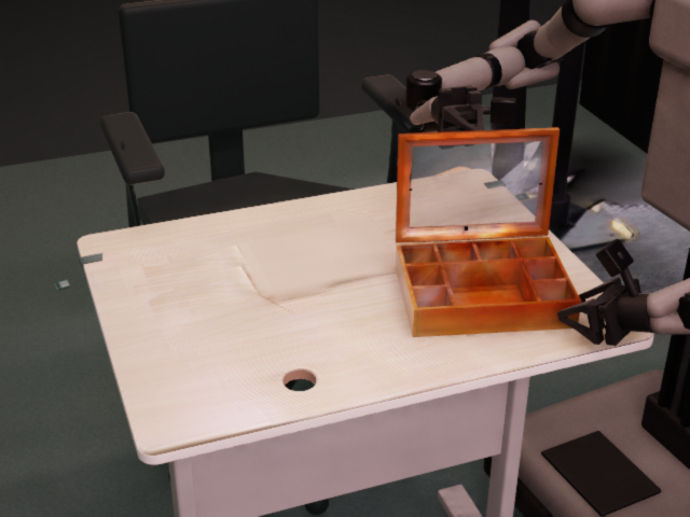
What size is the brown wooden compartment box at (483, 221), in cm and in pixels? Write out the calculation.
Real span ≈ 32.1 cm
Opposite edges: (479, 130), (490, 332)
Apparent span = √((490 - 479)² + (332 - 130)²) = 202 px
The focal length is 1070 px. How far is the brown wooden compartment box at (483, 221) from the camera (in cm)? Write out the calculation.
Distance from the camera = focal length · real span / apparent span = 1070 · 32.1 / 202 = 170.0 cm
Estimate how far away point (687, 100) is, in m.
1.753
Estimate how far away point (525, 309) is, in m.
1.626
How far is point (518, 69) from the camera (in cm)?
201.9
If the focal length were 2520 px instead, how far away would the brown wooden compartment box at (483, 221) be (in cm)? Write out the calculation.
Distance from the camera = focal length · real span / apparent span = 2520 · 32.1 / 202 = 400.5 cm
